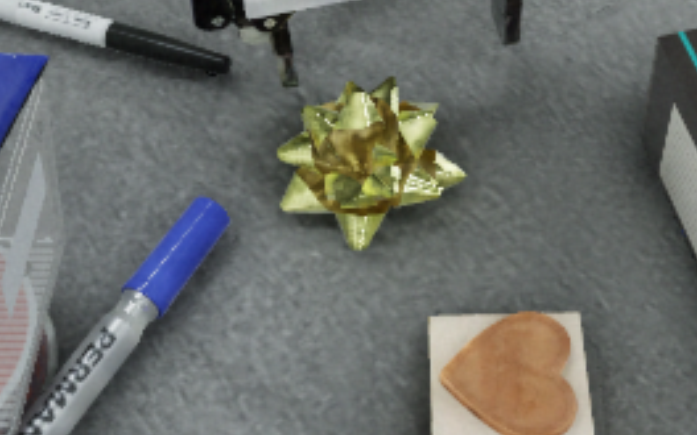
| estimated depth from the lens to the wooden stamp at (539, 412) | 15.6 inches. |
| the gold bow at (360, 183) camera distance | 18.8 inches. |
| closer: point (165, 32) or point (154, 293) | Point (154, 293). |
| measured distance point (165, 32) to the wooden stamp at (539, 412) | 9.8 inches. |
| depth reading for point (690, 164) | 17.3 inches. |
